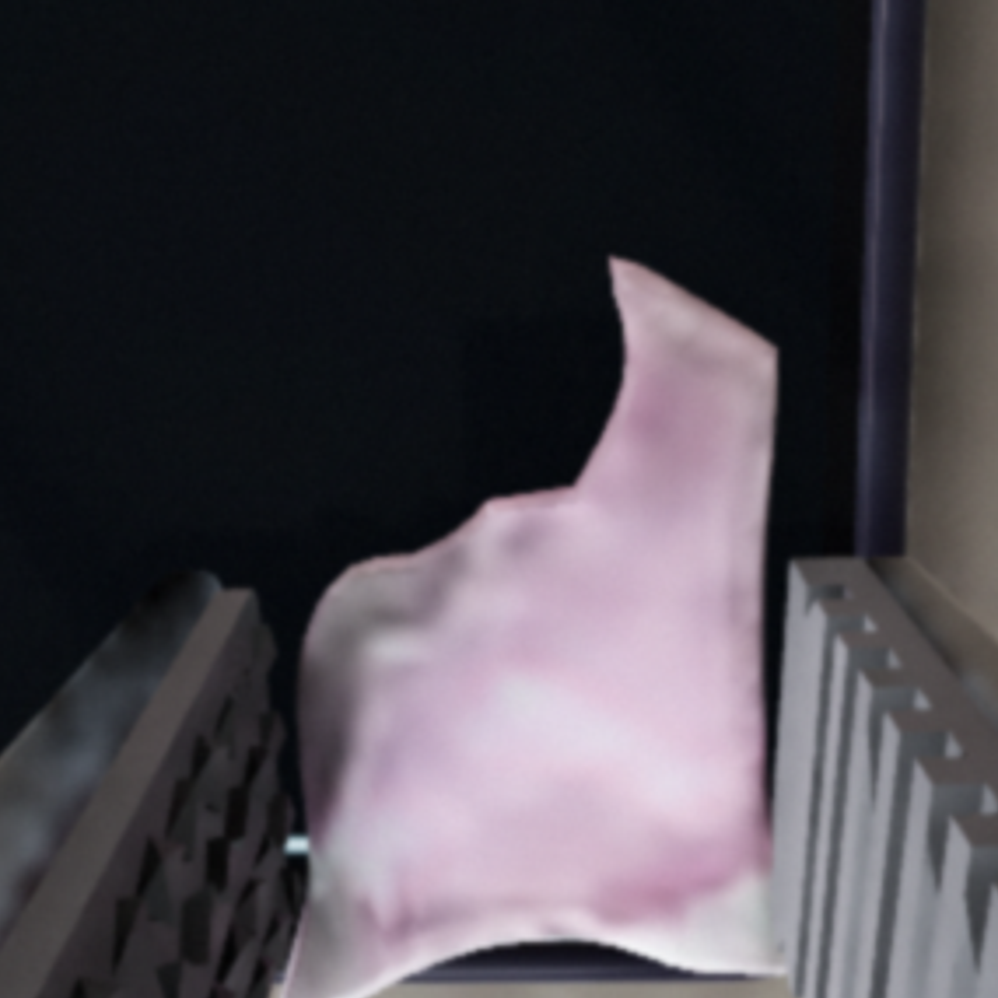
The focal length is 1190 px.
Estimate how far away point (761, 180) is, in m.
0.09
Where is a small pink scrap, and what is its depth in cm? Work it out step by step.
Location: (460, 719)
Opposite edges: (304, 642), (762, 637)
Apparent size = √((762 - 304)² + (642 - 637)²) = 458 px
Physical size ≈ 2.6 cm
Distance = focal length · physical size / apparent size = 1190 · 2.6 / 458 = 6.8 cm
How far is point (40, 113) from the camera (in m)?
0.09
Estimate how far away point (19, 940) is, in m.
0.04
